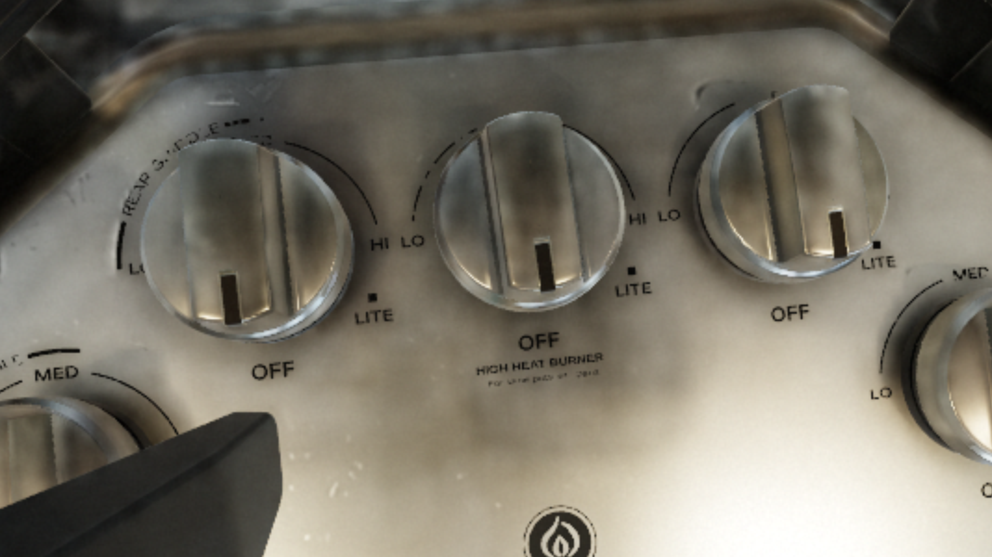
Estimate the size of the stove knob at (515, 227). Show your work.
Physical span ~ 4.2 cm
Endpoints: (460, 283), (596, 147)
Apparent span = sqrt((596 - 460)**2 + (283 - 147)**2) = 192 px
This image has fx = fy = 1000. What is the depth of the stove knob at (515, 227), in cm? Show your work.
Depth = focal length * physical span / apparent span = 1000 * 4.2 / 192 = 21.9 cm
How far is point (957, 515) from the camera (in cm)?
24.7
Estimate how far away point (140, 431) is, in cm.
22.7
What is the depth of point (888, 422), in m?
0.25
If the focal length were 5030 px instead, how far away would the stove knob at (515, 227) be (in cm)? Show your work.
Depth = focal length * physical span / apparent span = 5030 * 4.2 / 192 = 110.0 cm
